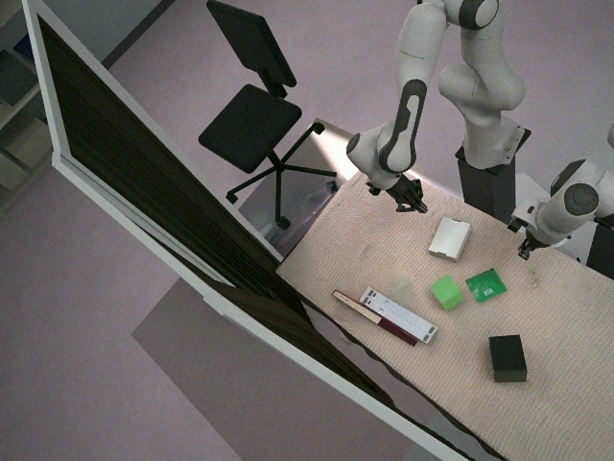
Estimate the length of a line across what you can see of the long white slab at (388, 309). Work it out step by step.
Physical span ≈ 26.2 cm
Opposite edges: (363, 294), (432, 336)
Apparent span = √((432 - 363)² + (336 - 294)²) = 81 px
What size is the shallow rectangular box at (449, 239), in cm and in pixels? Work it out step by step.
Physical span ≈ 13.6 cm
Opposite edges: (442, 258), (457, 221)
Apparent span = √((457 - 442)² + (258 - 221)²) = 40 px
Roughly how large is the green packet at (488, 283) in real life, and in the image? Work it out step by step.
Physical span ≈ 9.2 cm
Opposite edges: (471, 291), (499, 279)
Apparent span = √((499 - 471)² + (291 - 279)²) = 30 px
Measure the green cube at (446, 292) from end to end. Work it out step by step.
Physical span ≈ 9.5 cm
Opposite edges: (438, 280), (455, 305)
Apparent span = √((455 - 438)² + (305 - 280)²) = 30 px
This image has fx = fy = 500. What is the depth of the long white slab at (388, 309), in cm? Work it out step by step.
Depth = focal length × physical span / apparent span = 500 × 26.2 / 81 = 161.7 cm
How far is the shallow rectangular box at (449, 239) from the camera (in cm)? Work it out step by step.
Depth = focal length × physical span / apparent span = 500 × 13.6 / 40 = 170.0 cm
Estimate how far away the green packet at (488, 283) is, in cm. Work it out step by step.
Depth = focal length × physical span / apparent span = 500 × 9.2 / 30 = 153.3 cm
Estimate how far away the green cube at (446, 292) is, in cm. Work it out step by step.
Depth = focal length × physical span / apparent span = 500 × 9.5 / 30 = 158.3 cm
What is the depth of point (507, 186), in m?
1.904
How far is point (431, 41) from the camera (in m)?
1.227
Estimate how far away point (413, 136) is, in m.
1.325
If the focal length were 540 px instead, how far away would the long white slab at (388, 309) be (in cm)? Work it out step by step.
Depth = focal length × physical span / apparent span = 540 × 26.2 / 81 = 174.7 cm
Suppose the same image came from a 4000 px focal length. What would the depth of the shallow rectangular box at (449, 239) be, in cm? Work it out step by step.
Depth = focal length × physical span / apparent span = 4000 × 13.6 / 40 = 1360.0 cm
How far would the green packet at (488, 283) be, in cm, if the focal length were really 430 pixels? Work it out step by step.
Depth = focal length × physical span / apparent span = 430 × 9.2 / 30 = 131.9 cm
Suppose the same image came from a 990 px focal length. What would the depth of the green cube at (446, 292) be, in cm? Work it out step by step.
Depth = focal length × physical span / apparent span = 990 × 9.5 / 30 = 313.5 cm
